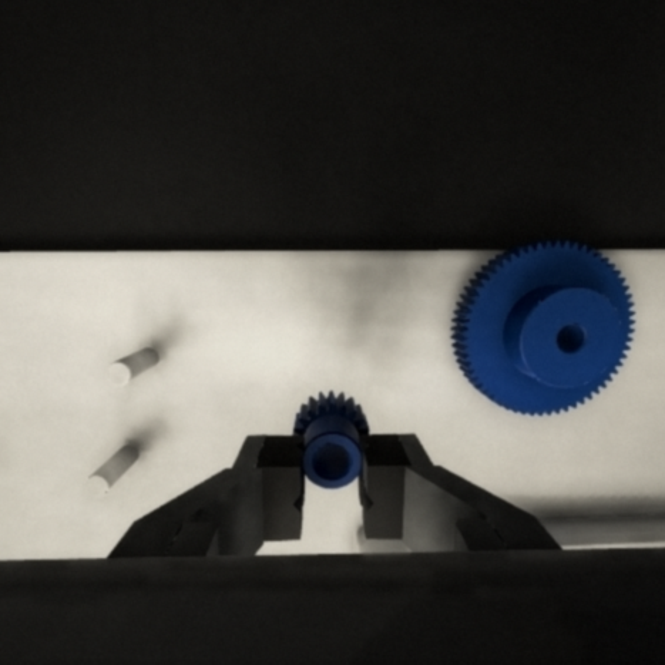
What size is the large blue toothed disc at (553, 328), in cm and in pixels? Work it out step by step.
Real size ≈ 6.3 cm
Opposite edges: (449, 328), (630, 328)
Apparent size = 630 - 449 = 181 px
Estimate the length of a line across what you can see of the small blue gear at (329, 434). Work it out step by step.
Real size ≈ 2.6 cm
Opposite edges: (318, 485), (339, 394)
Apparent size = √((339 - 318)² + (485 - 394)²) = 93 px
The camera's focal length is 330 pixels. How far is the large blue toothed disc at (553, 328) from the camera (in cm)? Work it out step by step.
Distance from the camera = focal length × real size / apparent size = 330 × 6.3 / 181 = 11.5 cm
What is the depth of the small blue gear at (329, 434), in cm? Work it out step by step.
Distance from the camera = focal length × real size / apparent size = 330 × 2.6 / 93 = 9.2 cm
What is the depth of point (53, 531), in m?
0.13
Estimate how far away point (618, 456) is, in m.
0.14
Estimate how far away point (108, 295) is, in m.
0.12
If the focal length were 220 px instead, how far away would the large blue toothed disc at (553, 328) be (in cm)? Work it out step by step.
Distance from the camera = focal length × real size / apparent size = 220 × 6.3 / 181 = 7.7 cm
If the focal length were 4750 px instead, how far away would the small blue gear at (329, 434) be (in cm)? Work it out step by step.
Distance from the camera = focal length × real size / apparent size = 4750 × 2.6 / 93 = 132.8 cm
